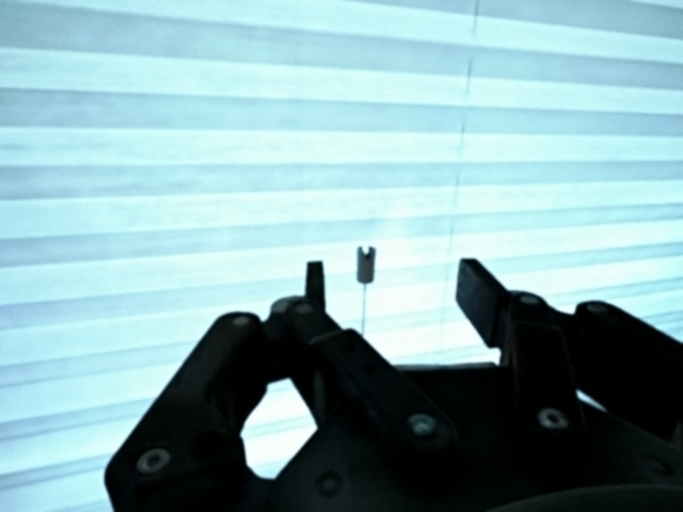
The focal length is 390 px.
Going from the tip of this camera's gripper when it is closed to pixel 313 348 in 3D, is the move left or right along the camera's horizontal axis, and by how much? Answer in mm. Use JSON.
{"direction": "left", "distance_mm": 28}

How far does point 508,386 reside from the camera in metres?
0.092

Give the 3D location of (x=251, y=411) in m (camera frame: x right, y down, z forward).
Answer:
(-0.026, 0.045, 0.113)

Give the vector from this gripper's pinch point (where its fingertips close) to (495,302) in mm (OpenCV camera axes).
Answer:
(32, 7, -39)

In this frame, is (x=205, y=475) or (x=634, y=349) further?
(x=634, y=349)

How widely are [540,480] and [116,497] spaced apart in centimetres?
7.3

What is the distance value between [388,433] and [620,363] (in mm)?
88

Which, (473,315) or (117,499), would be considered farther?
(473,315)

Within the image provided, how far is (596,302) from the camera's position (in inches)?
4.88

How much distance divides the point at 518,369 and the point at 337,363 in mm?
41

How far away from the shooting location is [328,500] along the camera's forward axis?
6.6 centimetres

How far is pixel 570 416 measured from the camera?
7.4 centimetres

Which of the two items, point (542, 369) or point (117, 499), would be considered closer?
point (117, 499)

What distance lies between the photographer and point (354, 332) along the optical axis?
0.329ft

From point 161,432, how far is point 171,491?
12mm

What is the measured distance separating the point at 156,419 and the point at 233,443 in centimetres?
1.8

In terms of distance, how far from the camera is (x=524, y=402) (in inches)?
3.06

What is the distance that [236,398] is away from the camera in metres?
0.115

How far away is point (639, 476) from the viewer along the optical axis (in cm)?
7.0

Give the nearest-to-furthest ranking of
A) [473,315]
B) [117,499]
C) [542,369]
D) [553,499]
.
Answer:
[553,499] → [117,499] → [542,369] → [473,315]

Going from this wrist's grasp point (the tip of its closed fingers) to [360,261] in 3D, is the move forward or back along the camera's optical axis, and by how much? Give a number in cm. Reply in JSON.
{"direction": "forward", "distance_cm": 7.2}

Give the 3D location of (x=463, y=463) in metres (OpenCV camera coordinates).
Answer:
(0.023, 0.038, 0.072)

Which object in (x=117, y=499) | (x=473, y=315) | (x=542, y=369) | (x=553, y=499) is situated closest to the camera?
(x=553, y=499)

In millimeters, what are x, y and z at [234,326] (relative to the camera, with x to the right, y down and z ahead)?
(-30, 20, 110)

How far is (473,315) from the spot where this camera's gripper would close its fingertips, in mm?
40

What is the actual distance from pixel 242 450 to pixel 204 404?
1.5 cm

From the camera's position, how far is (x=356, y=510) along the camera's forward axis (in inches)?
2.53
